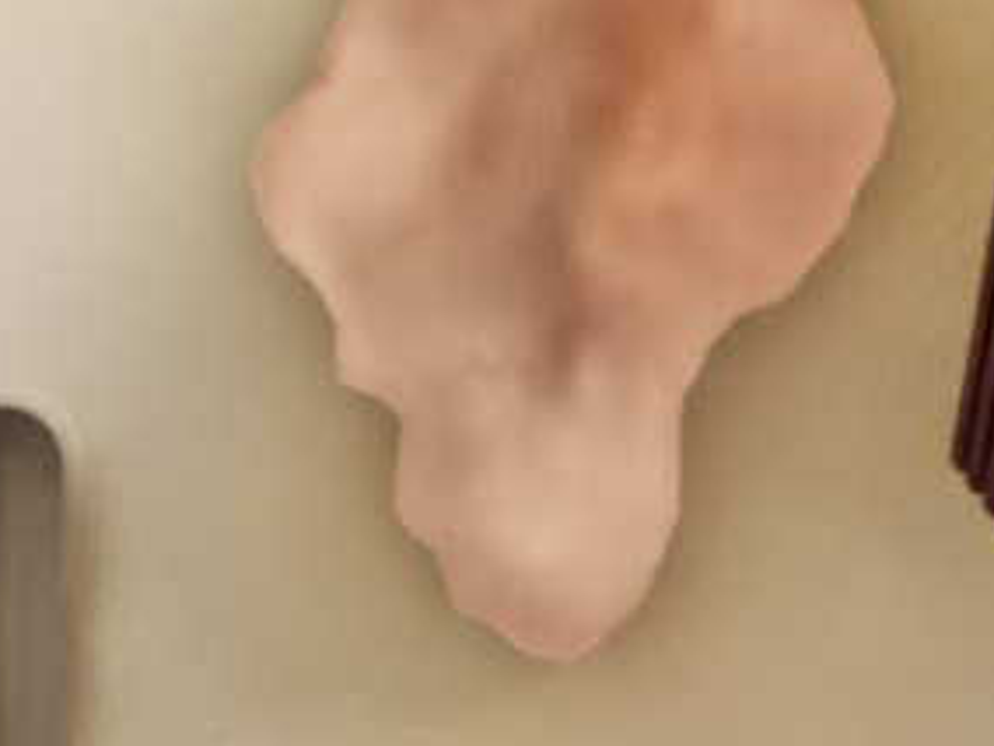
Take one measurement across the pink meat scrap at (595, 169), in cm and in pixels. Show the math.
True span: about 5.6 cm
Edges: (318, 64), (818, 255)
Span in pixels = sqrt((818 - 318)^2 + (255 - 64)^2) = 535 px
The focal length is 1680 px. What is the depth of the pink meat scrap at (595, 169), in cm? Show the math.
Distance from the camera = focal length * true span / span in pixels = 1680 * 5.6 / 535 = 17.6 cm
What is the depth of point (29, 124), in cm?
18.0
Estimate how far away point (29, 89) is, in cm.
17.9
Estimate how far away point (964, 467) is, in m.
0.119
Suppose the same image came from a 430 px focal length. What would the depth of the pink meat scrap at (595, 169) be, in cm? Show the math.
Distance from the camera = focal length * true span / span in pixels = 430 * 5.6 / 535 = 4.5 cm
